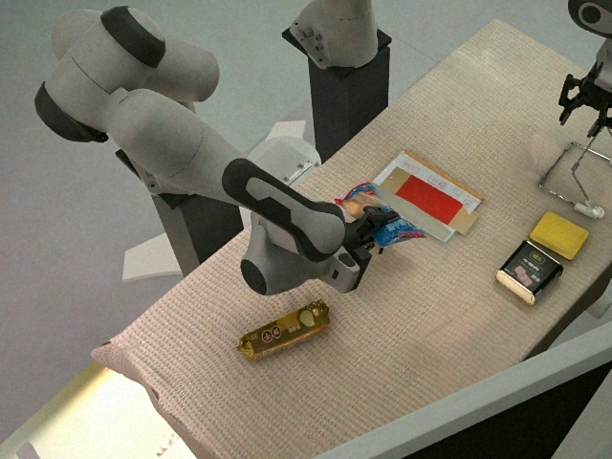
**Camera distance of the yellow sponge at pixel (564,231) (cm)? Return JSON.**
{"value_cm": 165}

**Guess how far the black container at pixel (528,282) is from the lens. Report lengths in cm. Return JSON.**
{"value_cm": 159}

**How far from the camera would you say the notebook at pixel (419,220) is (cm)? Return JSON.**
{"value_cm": 172}

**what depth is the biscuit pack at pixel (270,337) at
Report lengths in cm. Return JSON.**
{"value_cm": 155}

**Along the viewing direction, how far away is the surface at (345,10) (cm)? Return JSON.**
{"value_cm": 180}

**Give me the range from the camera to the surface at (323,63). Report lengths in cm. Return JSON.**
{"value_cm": 194}

